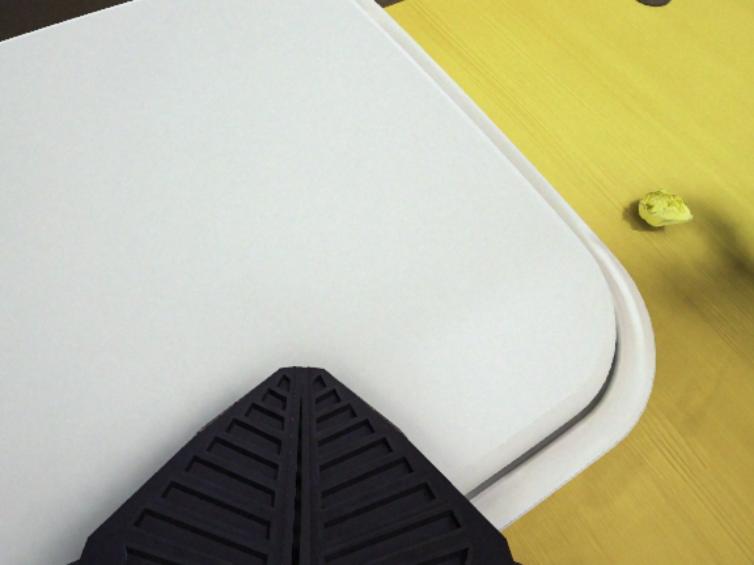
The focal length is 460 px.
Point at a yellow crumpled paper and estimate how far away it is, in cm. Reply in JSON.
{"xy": [656, 213], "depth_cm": 46.4}
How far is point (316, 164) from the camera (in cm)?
13.8
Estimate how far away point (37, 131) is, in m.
0.14
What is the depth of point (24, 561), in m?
0.09
